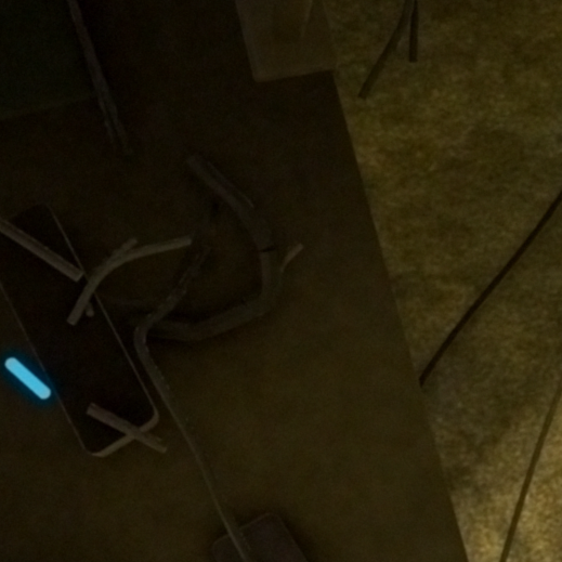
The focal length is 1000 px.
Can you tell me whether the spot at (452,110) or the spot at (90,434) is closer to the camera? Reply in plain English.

Pretty sure it's the spot at (90,434).

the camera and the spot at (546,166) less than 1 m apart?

No

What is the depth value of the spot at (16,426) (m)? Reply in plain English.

About 0.609 m.

